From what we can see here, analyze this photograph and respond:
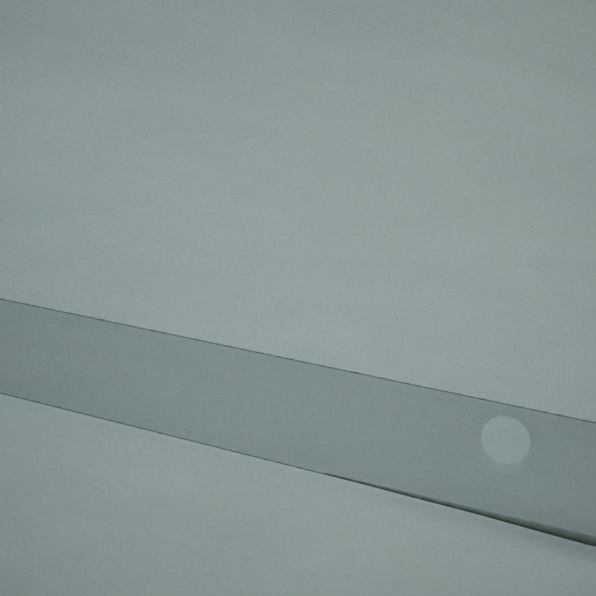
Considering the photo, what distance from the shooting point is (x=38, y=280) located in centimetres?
50.5

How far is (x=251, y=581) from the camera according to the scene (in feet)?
1.323

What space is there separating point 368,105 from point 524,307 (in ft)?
0.487

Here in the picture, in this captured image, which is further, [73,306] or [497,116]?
[497,116]

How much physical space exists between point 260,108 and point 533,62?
148 mm

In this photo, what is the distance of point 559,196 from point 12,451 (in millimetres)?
261

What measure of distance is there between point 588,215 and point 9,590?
0.294 meters

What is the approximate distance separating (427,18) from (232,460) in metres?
0.359

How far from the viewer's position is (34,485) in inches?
16.58

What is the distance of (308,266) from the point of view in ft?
1.773

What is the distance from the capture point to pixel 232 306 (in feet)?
1.676

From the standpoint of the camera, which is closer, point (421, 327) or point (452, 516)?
point (452, 516)

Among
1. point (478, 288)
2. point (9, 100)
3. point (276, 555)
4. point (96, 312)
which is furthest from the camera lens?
point (9, 100)

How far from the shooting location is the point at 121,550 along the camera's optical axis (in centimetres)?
40.5

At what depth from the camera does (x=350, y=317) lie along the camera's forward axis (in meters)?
0.517

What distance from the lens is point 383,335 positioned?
51.1cm

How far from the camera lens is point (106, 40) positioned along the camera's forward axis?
2.200ft

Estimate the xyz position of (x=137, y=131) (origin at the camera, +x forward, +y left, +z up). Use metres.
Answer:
(0.604, 0.057, 0.059)

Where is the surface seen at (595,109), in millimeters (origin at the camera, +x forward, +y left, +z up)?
(694, -122, 77)

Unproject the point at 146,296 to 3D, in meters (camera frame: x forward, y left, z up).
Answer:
(0.508, 0.045, 0.001)

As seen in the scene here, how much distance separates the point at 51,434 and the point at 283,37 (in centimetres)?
30.7

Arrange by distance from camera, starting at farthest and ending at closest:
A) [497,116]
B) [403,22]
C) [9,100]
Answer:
[403,22] → [497,116] → [9,100]

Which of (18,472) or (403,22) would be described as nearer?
(18,472)
